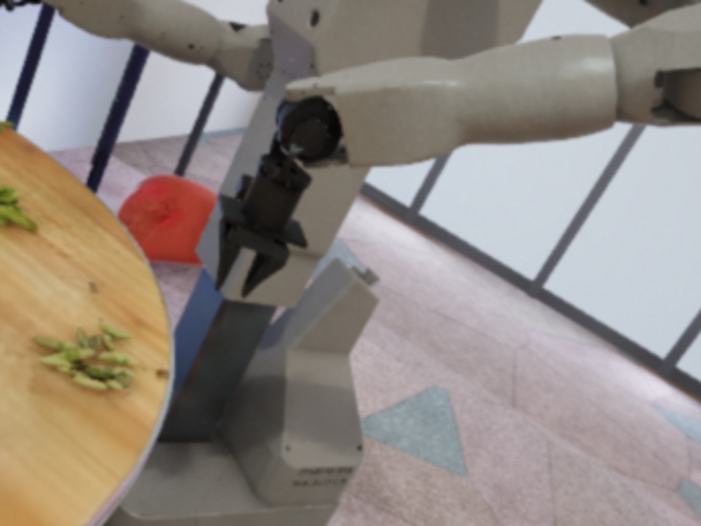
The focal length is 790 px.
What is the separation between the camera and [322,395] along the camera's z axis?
159.8cm

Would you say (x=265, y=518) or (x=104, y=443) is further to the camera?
(x=265, y=518)

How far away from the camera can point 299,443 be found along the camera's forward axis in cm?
151.3

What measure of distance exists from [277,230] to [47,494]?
37.2 cm

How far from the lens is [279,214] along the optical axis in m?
0.870

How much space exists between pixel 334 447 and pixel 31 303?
2.790 feet

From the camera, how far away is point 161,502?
1393mm

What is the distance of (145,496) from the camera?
138.8 centimetres

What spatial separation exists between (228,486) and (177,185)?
1.425 meters

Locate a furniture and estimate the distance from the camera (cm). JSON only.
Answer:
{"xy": [106, 147], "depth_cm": 244.9}

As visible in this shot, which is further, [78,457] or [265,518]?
[265,518]

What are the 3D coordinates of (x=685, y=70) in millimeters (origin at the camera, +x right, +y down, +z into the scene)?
(322, -185, 759)

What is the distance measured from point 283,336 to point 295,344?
0.120 feet

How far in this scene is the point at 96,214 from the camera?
1.089 meters

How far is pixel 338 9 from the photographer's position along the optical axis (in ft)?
3.816

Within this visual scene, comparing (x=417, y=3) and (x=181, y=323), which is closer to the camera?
(x=417, y=3)

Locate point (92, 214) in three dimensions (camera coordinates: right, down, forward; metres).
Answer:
(-0.354, -0.067, 1.084)

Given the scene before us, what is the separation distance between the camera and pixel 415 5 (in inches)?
48.21
